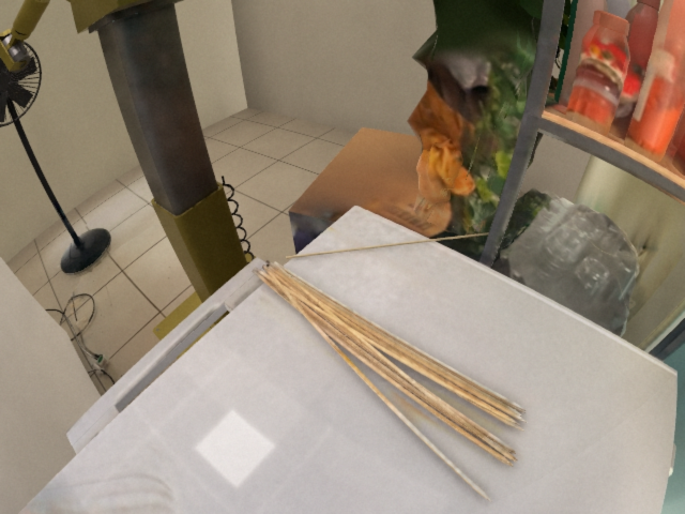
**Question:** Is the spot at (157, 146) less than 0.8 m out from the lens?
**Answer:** yep

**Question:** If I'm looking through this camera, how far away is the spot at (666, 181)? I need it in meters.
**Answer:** 0.199 m

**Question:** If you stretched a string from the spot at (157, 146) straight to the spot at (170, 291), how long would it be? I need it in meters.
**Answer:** 1.178 m

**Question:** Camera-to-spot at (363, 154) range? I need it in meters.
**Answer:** 0.669 m

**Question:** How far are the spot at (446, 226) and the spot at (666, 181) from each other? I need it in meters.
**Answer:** 0.326 m

